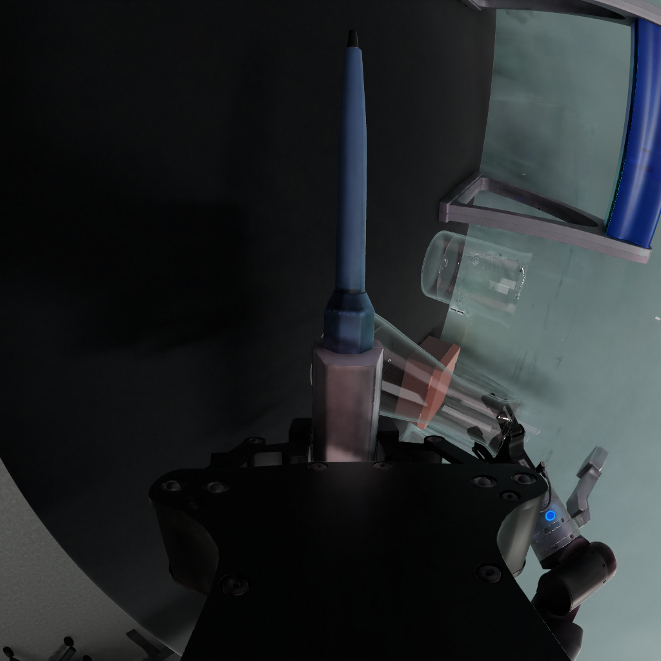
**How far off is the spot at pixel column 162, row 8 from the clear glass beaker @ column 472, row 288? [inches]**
~13.8 inches

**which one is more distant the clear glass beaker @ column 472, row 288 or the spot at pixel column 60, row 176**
The clear glass beaker @ column 472, row 288

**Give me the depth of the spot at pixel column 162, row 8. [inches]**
~2.7 inches

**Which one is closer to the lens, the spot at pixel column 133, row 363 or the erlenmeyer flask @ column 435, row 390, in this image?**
The spot at pixel column 133, row 363

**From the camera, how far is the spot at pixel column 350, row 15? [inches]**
~5.4 inches

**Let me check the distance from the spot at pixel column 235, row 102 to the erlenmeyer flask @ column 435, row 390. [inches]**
~8.1 inches

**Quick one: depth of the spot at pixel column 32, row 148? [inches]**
~2.4 inches

